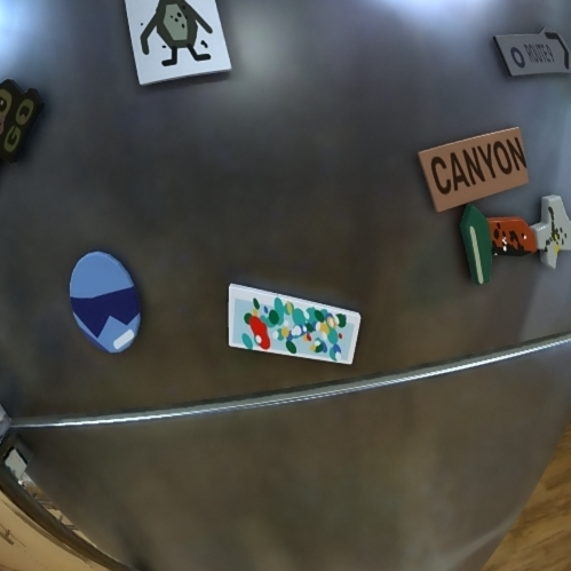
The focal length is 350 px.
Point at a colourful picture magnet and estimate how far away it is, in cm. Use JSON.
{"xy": [334, 339], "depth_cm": 24.4}
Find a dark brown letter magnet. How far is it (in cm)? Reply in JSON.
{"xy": [16, 106], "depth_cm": 14.5}
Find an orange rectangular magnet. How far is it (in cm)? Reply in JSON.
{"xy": [491, 163], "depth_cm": 18.6}
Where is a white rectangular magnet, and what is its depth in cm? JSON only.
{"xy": [164, 20], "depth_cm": 13.4}
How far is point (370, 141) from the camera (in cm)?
18.4
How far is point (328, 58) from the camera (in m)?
0.158
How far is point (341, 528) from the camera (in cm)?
39.1
